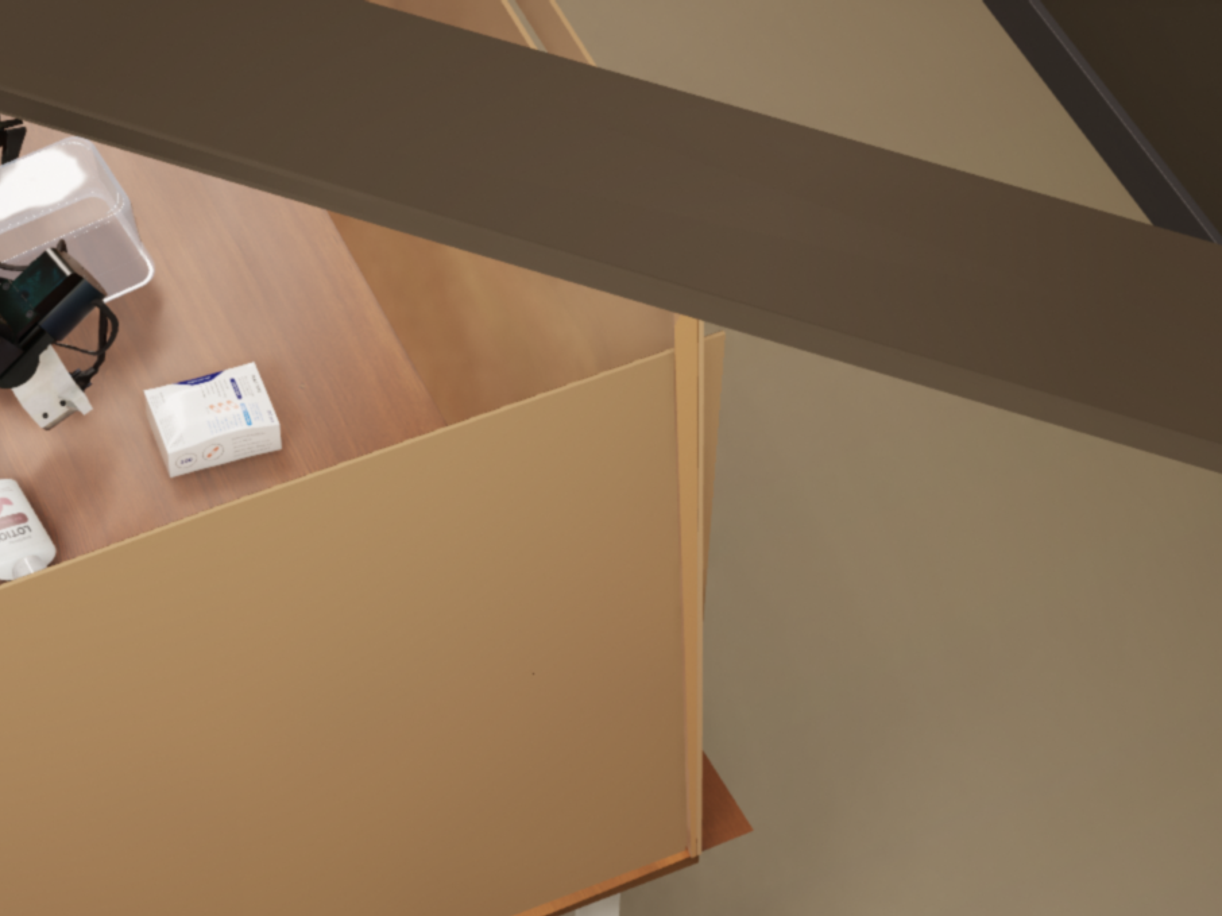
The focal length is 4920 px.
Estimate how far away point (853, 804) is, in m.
5.189
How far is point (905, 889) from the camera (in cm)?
512.3
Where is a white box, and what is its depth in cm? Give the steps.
Pixel: (208, 426)
Edges: (154, 435), (271, 404)
Size in the image = sqrt((271 - 154)^2 + (435 - 404)^2) = 121 px
Physical size ≈ 11.1 cm
Distance from the camera = focal length * physical size / size in the image = 4920 * 11.1 / 121 = 451.3 cm
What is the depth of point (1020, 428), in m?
5.512
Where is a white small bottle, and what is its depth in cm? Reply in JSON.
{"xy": [8, 516], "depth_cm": 442.5}
